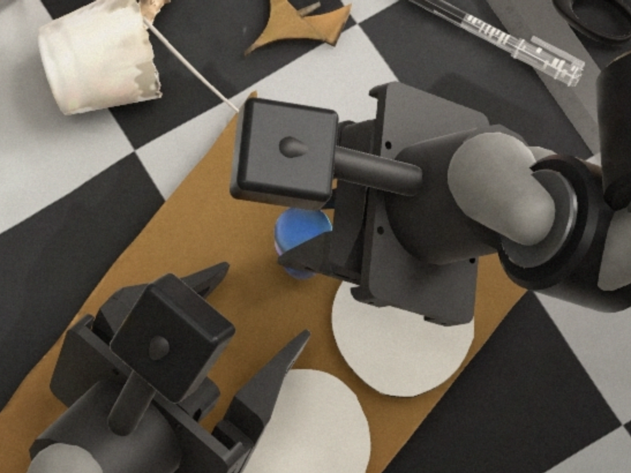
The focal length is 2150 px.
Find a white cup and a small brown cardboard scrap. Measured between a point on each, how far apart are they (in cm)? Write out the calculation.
White cup: pixel (80, 54), depth: about 109.4 cm
Small brown cardboard scrap: pixel (292, 25), depth: about 113.8 cm
Offset in the image plane: about 11.2 cm
Depth offset = 113.8 - 109.4 = 4.4 cm
Straight-line distance = sqrt(offset in the image plane^2 + depth offset^2) = sqrt(11.2^2 + 4.4^2) = 12.0 cm
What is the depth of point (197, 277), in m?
1.065
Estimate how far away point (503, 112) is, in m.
1.131
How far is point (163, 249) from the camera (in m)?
1.116
